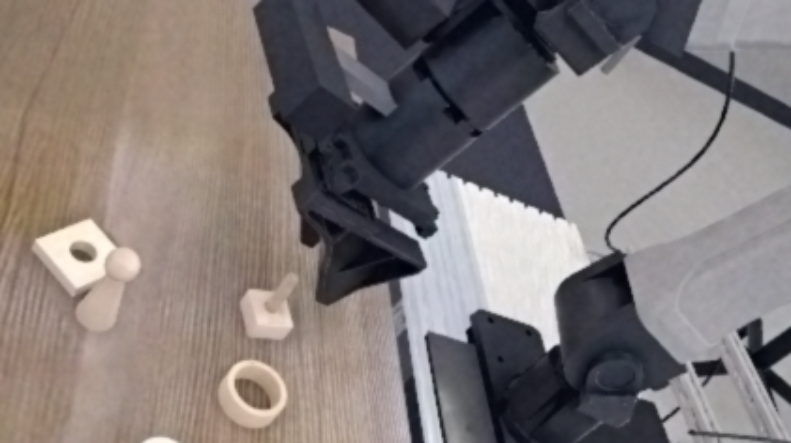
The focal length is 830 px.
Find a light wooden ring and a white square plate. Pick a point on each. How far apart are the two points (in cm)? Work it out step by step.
Light wooden ring: at (235, 408), depth ≈ 50.2 cm
White square plate: at (77, 282), depth ≈ 50.9 cm
Gap in the image plane ≈ 12.4 cm
Depth gap = 50.9 − 50.2 = 0.7 cm
Total distance = √(gap in the image plane² + depth gap²) = √(12.4² + 0.7²) = 12.4 cm
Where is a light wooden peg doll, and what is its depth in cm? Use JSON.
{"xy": [117, 274], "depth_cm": 47.2}
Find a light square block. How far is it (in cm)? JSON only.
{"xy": [260, 329], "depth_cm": 55.6}
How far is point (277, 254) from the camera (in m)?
0.630
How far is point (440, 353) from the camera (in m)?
0.649
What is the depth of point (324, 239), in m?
0.455
